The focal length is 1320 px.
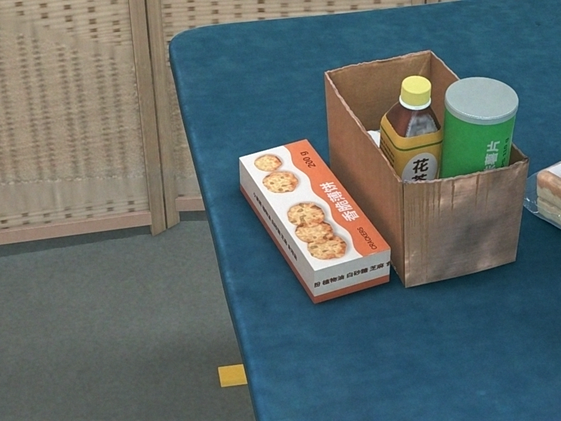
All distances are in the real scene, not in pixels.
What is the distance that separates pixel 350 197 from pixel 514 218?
18.6 cm

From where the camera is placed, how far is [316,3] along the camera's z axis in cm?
242.2

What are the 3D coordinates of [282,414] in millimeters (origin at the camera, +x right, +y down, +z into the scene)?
(2, 201, 1301)

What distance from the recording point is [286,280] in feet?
4.788

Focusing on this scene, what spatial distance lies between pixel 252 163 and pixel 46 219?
113.9 centimetres

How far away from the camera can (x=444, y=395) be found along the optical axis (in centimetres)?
131.9

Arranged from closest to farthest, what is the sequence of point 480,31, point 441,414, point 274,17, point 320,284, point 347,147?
point 441,414 < point 320,284 < point 347,147 < point 480,31 < point 274,17

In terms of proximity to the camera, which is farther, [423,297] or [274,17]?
[274,17]

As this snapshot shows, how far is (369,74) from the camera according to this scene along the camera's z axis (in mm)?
1554

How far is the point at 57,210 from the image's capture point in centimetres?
259.8

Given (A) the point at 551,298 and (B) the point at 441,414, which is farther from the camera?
(A) the point at 551,298

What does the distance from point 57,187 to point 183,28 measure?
40.5 centimetres

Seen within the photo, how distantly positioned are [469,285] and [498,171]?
143 millimetres

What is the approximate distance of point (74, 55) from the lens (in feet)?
7.862

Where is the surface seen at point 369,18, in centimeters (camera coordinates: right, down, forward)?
(12.9, -27.7, 191.0)

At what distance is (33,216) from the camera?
2593 millimetres

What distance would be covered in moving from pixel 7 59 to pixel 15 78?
0.135 ft

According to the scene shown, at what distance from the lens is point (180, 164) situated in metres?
2.632

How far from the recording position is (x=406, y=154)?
1.398m

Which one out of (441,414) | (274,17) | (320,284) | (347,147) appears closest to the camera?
(441,414)

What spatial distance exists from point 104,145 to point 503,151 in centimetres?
129.0

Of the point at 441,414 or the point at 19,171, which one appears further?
the point at 19,171

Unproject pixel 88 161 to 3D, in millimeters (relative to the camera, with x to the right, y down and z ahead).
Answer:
(-370, -93, 2546)
